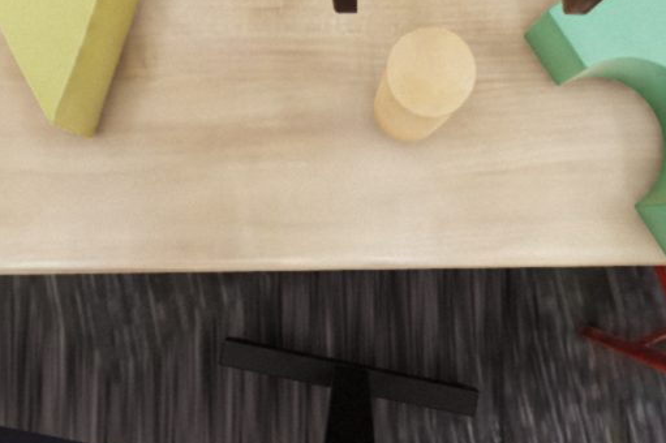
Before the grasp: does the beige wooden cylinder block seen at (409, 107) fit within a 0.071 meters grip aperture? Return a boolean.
True
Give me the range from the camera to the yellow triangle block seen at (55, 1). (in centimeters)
Approx. 24.1 centimeters.
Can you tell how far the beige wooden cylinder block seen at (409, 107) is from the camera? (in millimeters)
Approx. 205 millimeters.
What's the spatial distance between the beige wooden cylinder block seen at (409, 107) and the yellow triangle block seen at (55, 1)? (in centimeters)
Approx. 18.0 centimeters.
